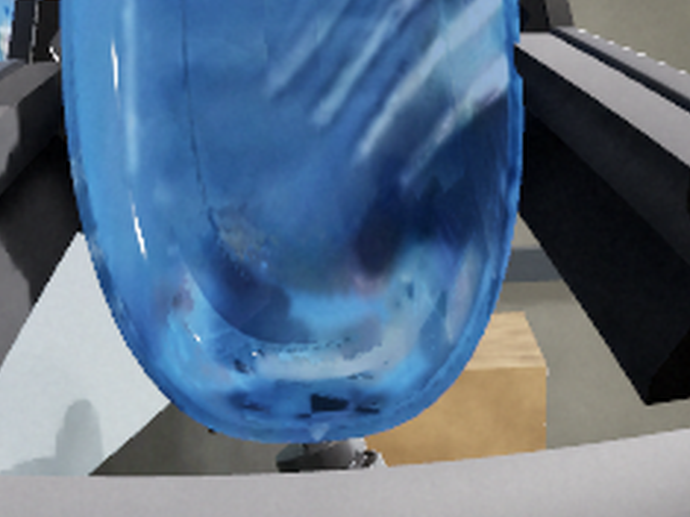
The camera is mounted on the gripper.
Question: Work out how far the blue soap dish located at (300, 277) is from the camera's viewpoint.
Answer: 4.4 inches

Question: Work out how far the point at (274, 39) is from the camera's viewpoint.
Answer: 4.2 inches

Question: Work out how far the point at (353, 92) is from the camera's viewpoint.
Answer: 4.3 inches

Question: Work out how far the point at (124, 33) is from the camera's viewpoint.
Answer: 3.9 inches

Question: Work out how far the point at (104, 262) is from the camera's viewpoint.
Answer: 3.6 inches

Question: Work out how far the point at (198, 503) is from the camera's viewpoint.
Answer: 0.9 inches

